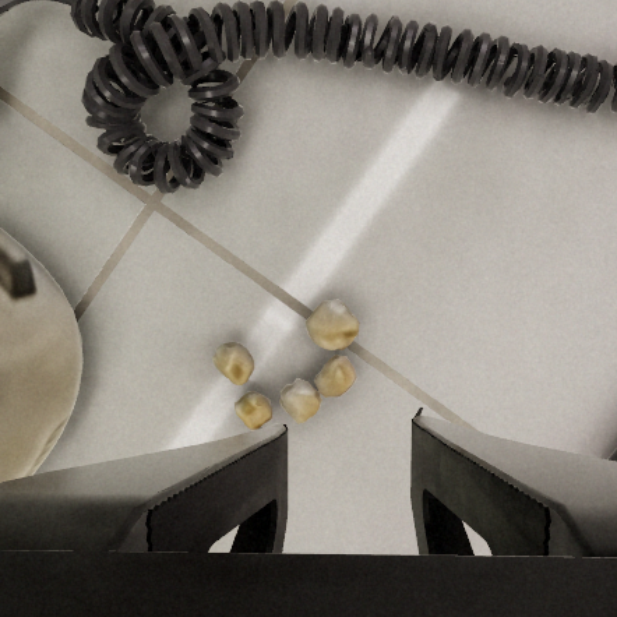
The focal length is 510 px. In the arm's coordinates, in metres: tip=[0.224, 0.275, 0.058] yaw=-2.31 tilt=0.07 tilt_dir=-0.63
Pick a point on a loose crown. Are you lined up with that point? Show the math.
Loose crown: pixel (235, 356)
Where the gripper would land: (354, 368)
Offset right in the image ~ -0.038 m
Offset up in the image ~ 0.005 m
Image right, in the arm's axes = (cos(yaw), sin(yaw)) = (cos(-2.31), sin(-2.31)) = (-0.674, -0.739)
Image up, in the arm's axes = (-sin(yaw), cos(yaw)) = (0.739, -0.674)
Move = offset right * image right + offset up * image up = -0.038 * (-0.674, -0.739) + 0.005 * (0.739, -0.674) = (0.029, 0.025) m
New position = tip + move = (0.224, 0.275) + (0.029, 0.025) = (0.253, 0.300) m
Length of the move = sqrt(0.029**2 + 0.025**2) = 0.038 m
Lined up (within 0.02 m)? 0.038 >= 0.02, so no
